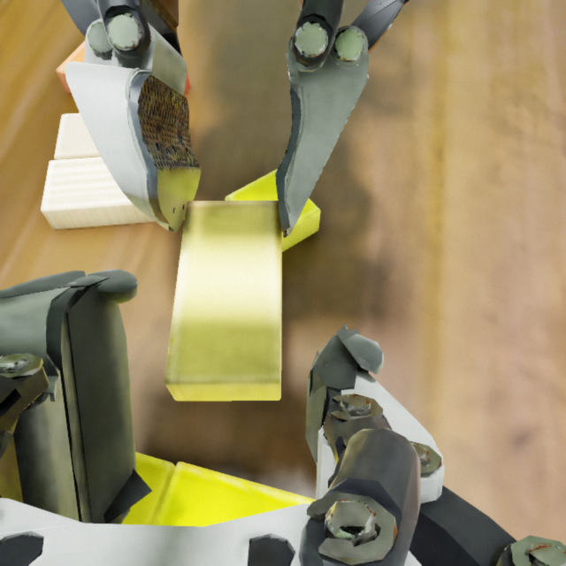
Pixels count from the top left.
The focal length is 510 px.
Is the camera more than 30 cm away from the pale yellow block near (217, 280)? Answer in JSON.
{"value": false}

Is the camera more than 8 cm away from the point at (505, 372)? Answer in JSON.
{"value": true}

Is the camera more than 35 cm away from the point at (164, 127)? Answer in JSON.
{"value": false}

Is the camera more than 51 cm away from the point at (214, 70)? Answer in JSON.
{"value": false}

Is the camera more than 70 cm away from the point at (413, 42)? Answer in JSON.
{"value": false}

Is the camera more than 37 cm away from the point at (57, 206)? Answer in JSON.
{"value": false}

